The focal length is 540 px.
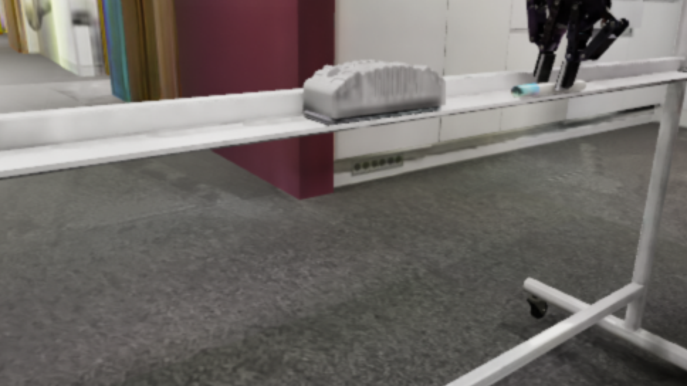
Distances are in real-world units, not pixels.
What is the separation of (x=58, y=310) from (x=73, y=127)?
1208mm

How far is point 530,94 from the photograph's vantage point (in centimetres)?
65.2

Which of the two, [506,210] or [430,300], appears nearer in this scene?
[430,300]

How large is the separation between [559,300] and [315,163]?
3.946 ft

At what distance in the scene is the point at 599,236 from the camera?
191.5 centimetres

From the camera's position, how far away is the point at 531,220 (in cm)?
205.2

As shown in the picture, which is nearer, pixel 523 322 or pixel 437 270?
pixel 523 322

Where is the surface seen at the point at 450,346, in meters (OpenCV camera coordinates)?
(0.254, 0.364, 1.293)

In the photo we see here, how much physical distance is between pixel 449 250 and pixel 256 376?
0.83 m

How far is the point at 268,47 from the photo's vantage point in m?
2.24

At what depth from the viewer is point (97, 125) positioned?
432 mm

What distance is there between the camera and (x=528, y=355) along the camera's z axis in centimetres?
91.7

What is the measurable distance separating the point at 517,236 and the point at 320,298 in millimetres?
804

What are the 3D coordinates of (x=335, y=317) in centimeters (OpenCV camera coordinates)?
(-1.9, 31.9, 141.6)

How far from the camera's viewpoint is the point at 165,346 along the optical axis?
1.30 meters

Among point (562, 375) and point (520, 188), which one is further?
point (520, 188)

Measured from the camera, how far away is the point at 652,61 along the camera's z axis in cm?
90.0
